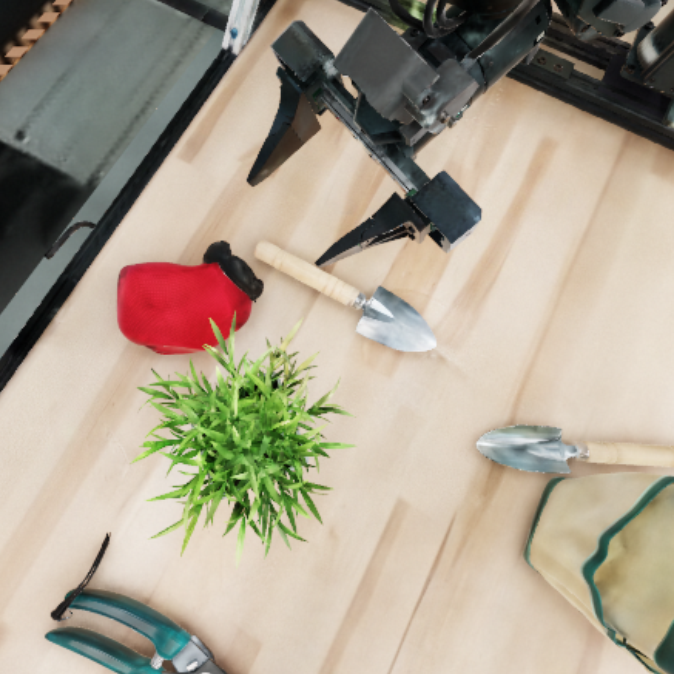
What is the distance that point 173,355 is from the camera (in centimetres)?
34.7

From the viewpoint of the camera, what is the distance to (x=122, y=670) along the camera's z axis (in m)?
0.289

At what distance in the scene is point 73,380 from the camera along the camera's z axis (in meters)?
0.331

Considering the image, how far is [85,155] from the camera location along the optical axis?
1258 millimetres

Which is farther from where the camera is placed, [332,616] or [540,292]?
[540,292]

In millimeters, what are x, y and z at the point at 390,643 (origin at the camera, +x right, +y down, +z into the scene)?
(33, 220, 334)

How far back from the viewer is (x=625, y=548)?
0.974ft

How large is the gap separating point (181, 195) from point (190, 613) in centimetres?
33.9

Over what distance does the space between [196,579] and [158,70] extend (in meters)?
1.583

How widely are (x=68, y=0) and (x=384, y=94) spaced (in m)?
1.822

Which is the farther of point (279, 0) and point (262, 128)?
point (279, 0)

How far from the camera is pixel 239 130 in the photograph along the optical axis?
15.48 inches

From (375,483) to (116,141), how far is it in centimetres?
141.2

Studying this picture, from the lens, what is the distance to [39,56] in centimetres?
129.6

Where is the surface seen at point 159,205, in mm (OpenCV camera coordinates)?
(-166, -122, 368)

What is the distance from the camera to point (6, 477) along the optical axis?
31.1 cm
